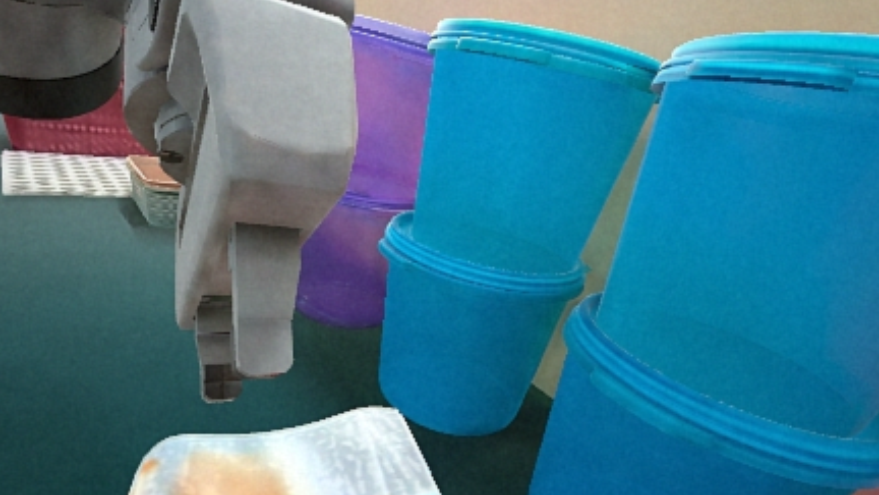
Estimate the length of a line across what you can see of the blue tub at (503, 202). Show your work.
Physical size ≈ 17.0 cm
Edges: (504, 270), (548, 51)
Apparent size = √((548 - 504)² + (270 - 51)²) = 223 px
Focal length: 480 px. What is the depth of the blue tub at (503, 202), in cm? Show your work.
Depth = focal length · physical size / apparent size = 480 · 17.0 / 223 = 36.6 cm
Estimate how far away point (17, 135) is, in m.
1.18
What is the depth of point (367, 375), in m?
0.58
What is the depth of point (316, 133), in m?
0.13
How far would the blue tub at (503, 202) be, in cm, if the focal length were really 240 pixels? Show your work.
Depth = focal length · physical size / apparent size = 240 · 17.0 / 223 = 18.3 cm
